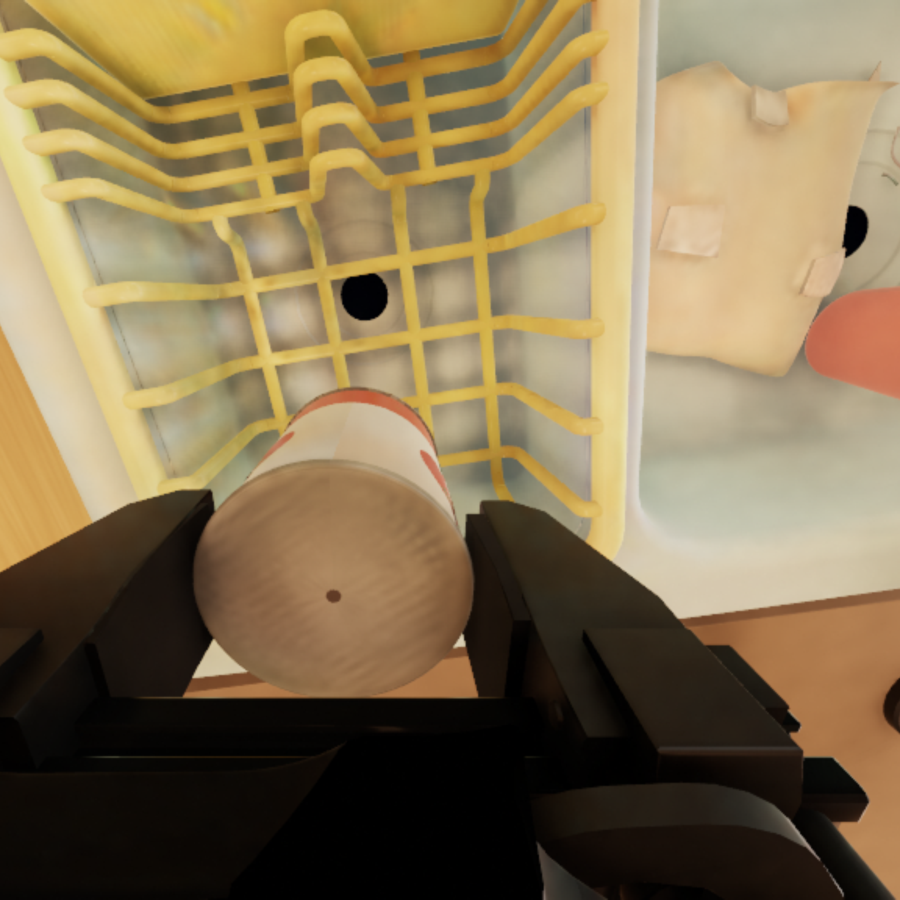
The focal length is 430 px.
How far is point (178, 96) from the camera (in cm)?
13.5
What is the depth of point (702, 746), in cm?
3.2
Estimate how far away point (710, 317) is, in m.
0.15
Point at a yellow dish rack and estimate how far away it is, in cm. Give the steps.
Pixel: (289, 32)
Opposite edges: (50, 280), (631, 280)
Size in the image = 631 - 50 = 581 px
Actual size ≈ 13.3 cm
Distance = focal length × actual size / size in the image = 430 × 13.3 / 581 = 9.8 cm
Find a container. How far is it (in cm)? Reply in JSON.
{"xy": [363, 478], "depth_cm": 6.3}
